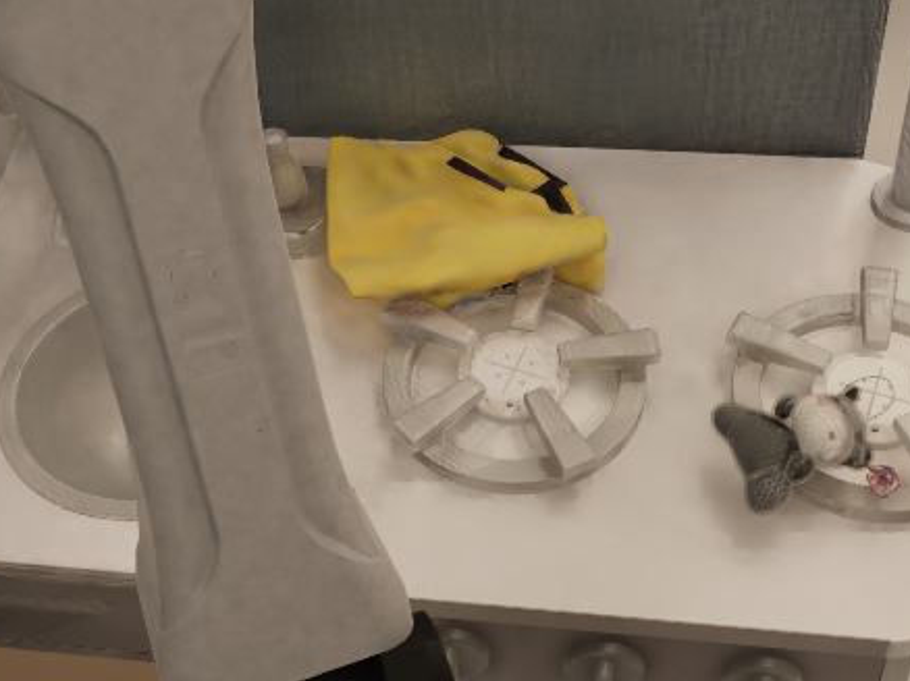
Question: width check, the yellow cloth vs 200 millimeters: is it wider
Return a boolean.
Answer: false

